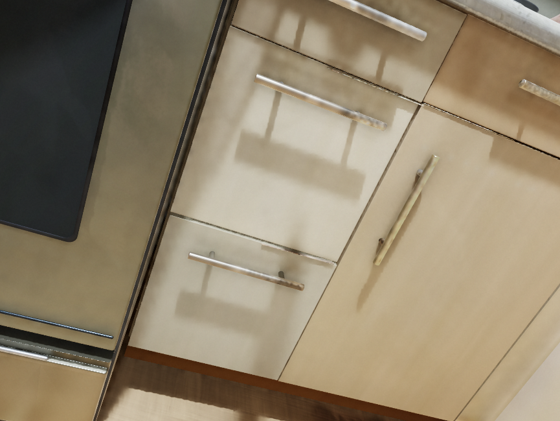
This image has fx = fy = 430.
Query: Would the surface at 306,383 be farther from the viewpoint than the counter drawer located at 541,114? Yes or no?
Result: yes
Query: Estimate the camera's range to the surface at 404,112. Use inches.
Result: 25.3 inches
Query: Let me know the depth of the surface at 58,222. Use inches.
Result: 20.9 inches
Query: From the camera's viewpoint, is the surface at 91,186 closer in than the surface at 476,390? Yes or no?
Result: yes
Query: Does the surface at 520,98 appear closer to the camera than the surface at 86,84 in this picture? Yes or no?
Result: no
Query: Report the point-to-point distance between the counter drawer located at 541,114 and the surface at 58,222. Use inches.
Result: 27.9 inches
